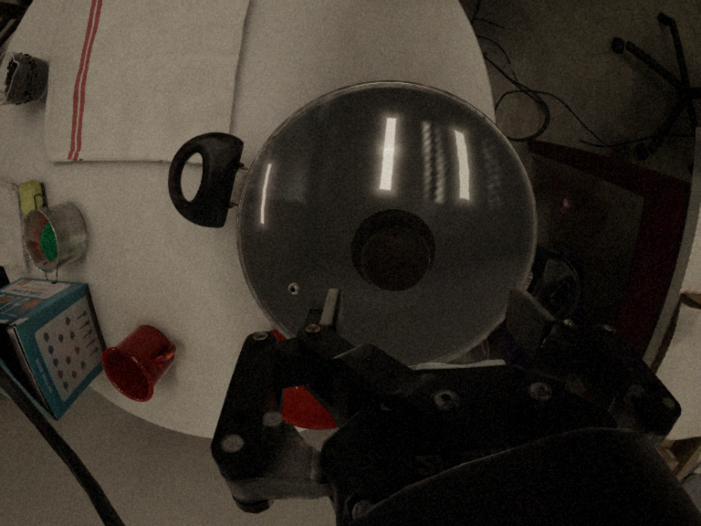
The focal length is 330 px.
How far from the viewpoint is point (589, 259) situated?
1.11 meters

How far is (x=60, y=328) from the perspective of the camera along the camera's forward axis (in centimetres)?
33.7

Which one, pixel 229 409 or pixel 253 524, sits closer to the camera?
pixel 229 409

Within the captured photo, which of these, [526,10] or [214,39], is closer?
[214,39]

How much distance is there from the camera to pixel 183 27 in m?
0.28

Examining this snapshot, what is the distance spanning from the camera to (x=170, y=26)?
0.28 meters

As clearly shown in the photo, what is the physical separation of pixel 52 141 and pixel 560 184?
1412 mm

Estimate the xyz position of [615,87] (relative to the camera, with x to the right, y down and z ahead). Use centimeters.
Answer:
(105.2, -69.7, 87.4)

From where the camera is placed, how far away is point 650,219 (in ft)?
1.46

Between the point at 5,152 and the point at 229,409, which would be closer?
the point at 229,409

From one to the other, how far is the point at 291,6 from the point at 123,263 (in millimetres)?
396

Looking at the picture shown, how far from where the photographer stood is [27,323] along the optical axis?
0.27 meters

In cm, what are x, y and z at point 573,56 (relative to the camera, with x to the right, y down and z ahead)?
(83.3, -77.1, 85.9)

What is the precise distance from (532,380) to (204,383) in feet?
1.60

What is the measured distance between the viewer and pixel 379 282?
0.21m

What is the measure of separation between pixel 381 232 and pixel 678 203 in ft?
1.93

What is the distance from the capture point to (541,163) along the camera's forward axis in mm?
1008
